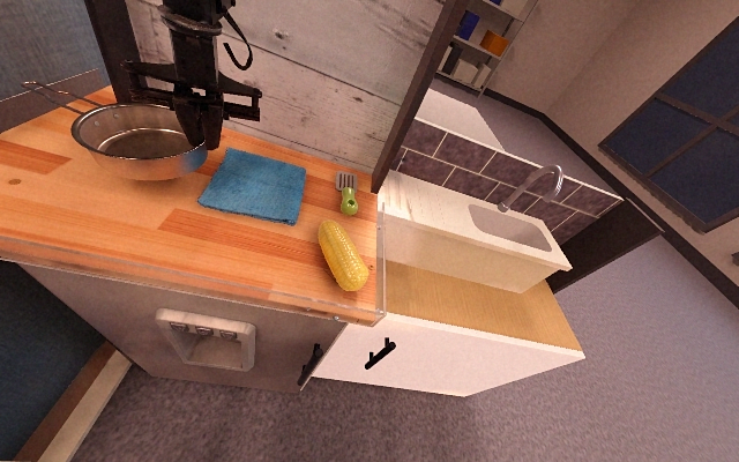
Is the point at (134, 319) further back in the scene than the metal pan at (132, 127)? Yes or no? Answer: yes
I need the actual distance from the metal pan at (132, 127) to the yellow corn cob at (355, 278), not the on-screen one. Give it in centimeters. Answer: Measured point to point, the metal pan at (132, 127) and the yellow corn cob at (355, 278) are 28.3 centimetres apart.
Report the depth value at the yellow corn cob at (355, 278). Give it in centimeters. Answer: The yellow corn cob at (355, 278) sits 24.1 centimetres from the camera.
